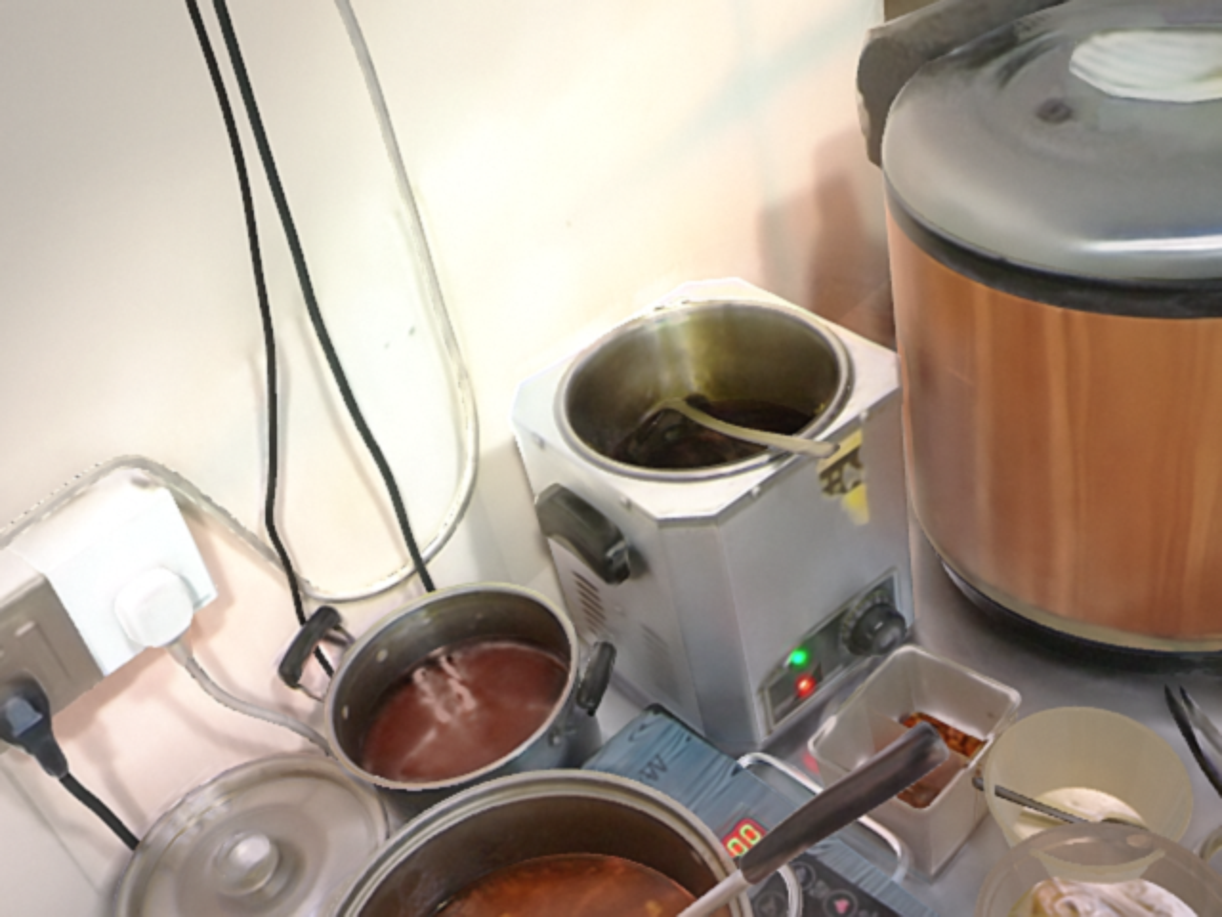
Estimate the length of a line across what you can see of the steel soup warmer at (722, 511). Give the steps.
Actual size ≈ 27.4 cm
Opposite edges: (557, 571), (902, 447)
Apparent size = √((902 − 557)² + (571 − 447)²) = 367 px
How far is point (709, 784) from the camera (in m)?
0.884
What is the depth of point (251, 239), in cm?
82.0
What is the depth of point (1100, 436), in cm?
83.0
